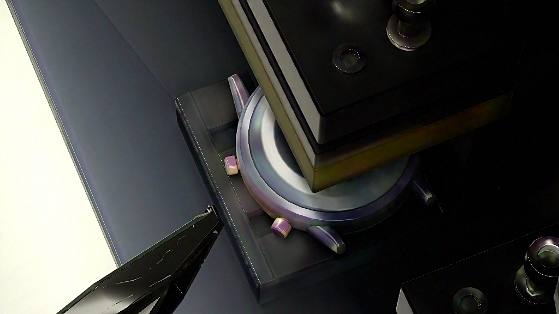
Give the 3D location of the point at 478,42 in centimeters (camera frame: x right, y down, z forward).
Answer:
(4.4, -2.5, 38.6)

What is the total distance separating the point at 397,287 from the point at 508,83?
0.088 meters

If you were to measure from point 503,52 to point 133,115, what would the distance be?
14.3 centimetres

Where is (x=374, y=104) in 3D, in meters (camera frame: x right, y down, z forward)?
(0.021, -0.012, 0.384)

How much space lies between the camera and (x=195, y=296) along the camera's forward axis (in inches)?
18.77

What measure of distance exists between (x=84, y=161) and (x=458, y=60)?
146 mm

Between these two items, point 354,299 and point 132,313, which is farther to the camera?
point 354,299

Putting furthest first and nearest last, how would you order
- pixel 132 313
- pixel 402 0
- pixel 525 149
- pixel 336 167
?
pixel 525 149
pixel 336 167
pixel 402 0
pixel 132 313

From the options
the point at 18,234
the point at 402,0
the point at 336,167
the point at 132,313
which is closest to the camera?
the point at 132,313

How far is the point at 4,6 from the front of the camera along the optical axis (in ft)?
1.717

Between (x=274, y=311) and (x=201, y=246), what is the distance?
12.6 cm

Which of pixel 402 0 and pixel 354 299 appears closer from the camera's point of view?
pixel 402 0

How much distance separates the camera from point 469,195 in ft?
1.548

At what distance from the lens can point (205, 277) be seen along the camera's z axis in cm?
47.9

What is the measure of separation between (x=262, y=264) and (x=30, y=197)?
76 millimetres

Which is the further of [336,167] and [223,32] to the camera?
[223,32]

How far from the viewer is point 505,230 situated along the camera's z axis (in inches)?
19.14

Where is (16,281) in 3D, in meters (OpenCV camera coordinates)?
(-0.073, 0.034, 0.487)

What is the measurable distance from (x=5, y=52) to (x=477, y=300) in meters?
0.206

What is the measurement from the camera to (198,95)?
48.5 cm

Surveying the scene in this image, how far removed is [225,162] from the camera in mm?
473

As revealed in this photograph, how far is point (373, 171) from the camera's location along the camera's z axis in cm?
46.5

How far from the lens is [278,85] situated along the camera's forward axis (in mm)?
410
